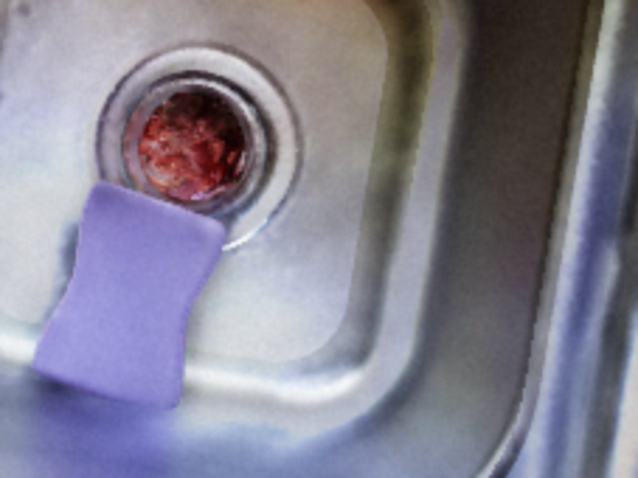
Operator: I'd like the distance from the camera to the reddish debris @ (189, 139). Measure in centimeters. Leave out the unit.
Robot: 54.4
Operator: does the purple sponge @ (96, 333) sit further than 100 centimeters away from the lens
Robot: no
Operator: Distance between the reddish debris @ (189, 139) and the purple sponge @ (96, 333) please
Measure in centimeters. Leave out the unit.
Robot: 11.1
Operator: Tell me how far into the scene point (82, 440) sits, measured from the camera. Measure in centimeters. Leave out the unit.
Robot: 46.0
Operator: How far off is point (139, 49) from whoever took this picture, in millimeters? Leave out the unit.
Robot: 543
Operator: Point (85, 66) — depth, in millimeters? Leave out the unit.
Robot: 540
